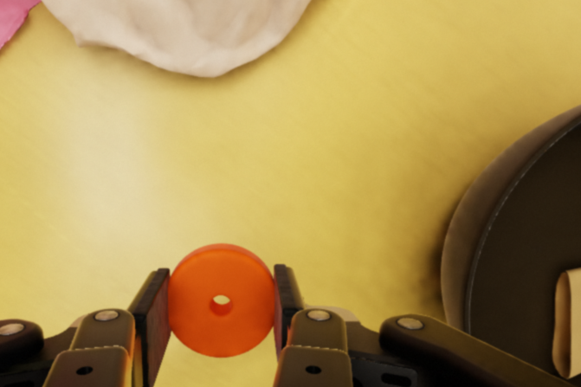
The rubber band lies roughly 8 in from the fingertips.
